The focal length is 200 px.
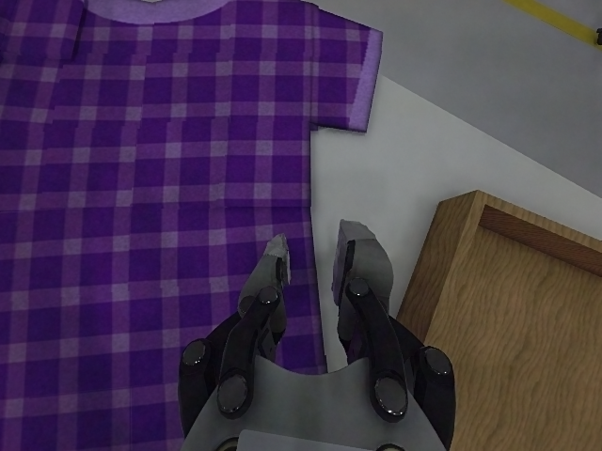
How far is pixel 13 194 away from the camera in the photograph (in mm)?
171

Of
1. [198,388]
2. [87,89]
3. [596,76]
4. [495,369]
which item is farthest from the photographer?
[596,76]

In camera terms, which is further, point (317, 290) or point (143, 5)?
point (143, 5)

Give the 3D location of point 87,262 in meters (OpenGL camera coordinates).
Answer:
(-0.178, -0.031, -0.165)

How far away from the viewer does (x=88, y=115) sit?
0.179 metres

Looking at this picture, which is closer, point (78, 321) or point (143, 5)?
point (78, 321)

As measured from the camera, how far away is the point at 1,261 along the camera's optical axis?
16.5cm

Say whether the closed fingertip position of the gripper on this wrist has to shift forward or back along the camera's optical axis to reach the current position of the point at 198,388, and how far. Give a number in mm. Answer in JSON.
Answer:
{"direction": "back", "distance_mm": 69}

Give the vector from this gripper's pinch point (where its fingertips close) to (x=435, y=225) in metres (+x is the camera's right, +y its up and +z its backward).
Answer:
(0.107, 0.009, -0.036)

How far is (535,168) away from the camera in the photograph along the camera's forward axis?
0.599ft

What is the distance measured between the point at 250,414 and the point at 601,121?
1763 mm

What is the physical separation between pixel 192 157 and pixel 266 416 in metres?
0.185

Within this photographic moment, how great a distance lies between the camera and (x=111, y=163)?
175mm

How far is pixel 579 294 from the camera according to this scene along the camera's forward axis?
16.7 centimetres

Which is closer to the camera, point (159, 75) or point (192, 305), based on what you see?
point (192, 305)

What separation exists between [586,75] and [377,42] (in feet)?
5.364

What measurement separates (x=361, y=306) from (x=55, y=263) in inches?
9.58

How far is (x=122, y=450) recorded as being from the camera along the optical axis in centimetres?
15.1

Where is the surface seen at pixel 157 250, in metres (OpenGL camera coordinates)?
(-0.120, -0.021, -0.167)

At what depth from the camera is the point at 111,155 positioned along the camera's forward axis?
175mm

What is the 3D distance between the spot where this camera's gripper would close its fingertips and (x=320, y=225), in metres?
0.044

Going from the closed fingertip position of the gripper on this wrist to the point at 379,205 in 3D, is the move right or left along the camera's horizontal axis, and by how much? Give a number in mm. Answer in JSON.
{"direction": "right", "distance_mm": 63}

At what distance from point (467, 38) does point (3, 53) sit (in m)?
1.573

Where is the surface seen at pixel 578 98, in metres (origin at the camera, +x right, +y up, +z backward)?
(1.326, 0.610, -0.955)

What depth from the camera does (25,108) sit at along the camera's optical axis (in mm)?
179

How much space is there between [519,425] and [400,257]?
0.155m

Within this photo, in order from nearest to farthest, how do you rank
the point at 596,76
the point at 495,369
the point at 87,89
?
the point at 495,369 < the point at 87,89 < the point at 596,76
